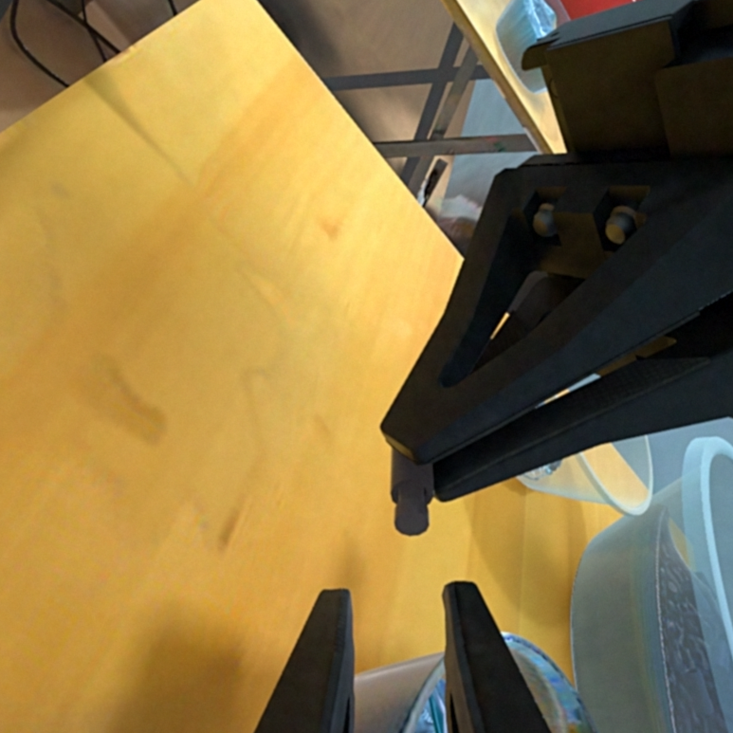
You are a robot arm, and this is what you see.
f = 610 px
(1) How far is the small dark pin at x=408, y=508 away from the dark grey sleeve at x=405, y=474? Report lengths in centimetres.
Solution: 0.8
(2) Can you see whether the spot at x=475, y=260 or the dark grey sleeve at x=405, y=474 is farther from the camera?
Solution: spot at x=475, y=260
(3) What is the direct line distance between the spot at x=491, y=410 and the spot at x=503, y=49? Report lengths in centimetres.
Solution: 73.9
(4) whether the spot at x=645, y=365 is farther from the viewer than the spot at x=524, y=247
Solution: Nope.
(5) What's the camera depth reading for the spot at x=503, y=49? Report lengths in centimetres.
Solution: 72.6
